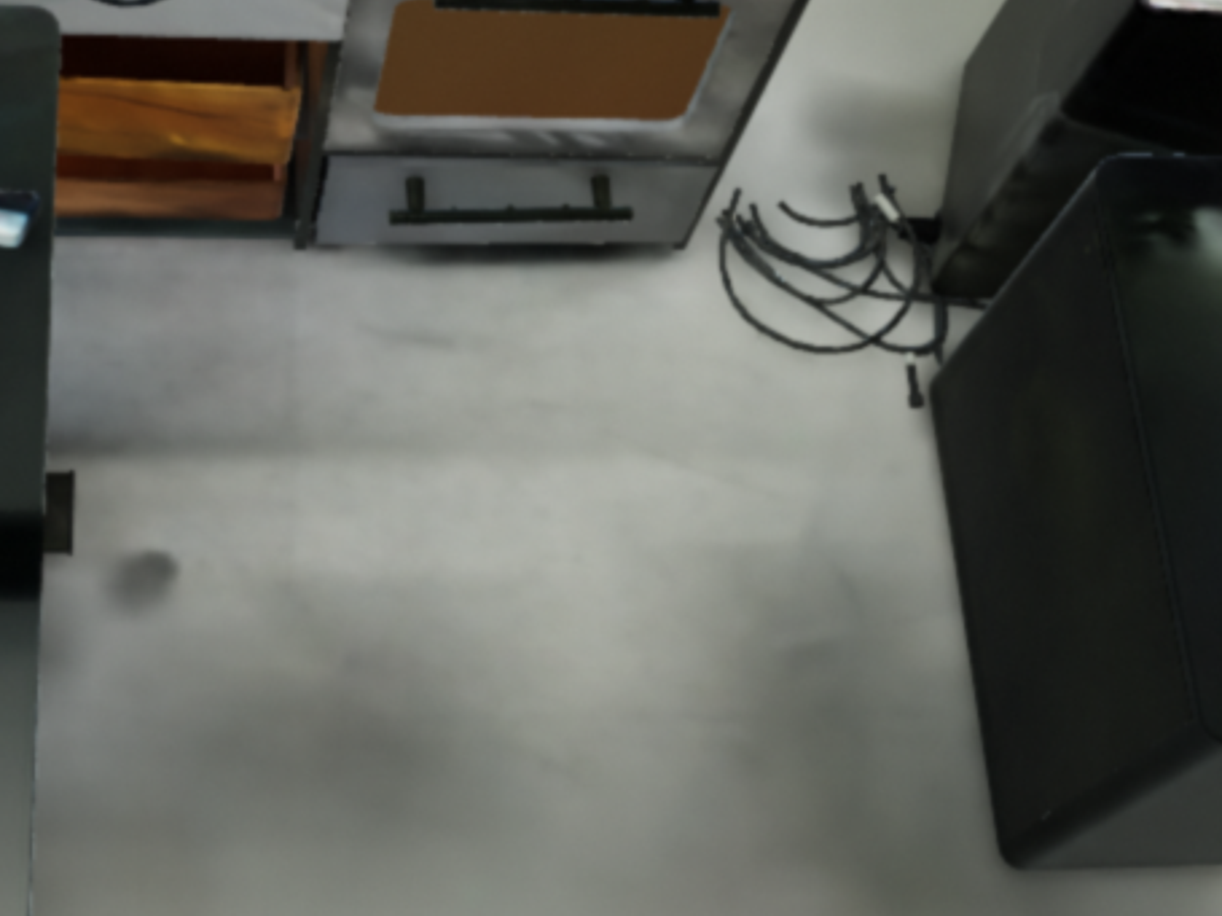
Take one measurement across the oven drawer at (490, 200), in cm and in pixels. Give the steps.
Actual size ≈ 33.1 cm
Endpoints: (319, 200), (700, 200)
Apparent size = 700 − 319 = 381 px
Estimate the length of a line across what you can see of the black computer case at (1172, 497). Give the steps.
Actual size ≈ 57.6 cm
Endpoints: (1172, 156), (1172, 866)
Apparent size = 866 − 156 = 710 px
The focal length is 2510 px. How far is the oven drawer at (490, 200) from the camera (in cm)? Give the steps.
Depth = focal length × actual size / apparent size = 2510 × 33.1 / 381 = 218.1 cm
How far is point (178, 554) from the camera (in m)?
2.117
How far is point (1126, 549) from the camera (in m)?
1.802
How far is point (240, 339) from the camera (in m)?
2.211
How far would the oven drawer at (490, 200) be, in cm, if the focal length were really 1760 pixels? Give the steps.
Depth = focal length × actual size / apparent size = 1760 × 33.1 / 381 = 152.9 cm
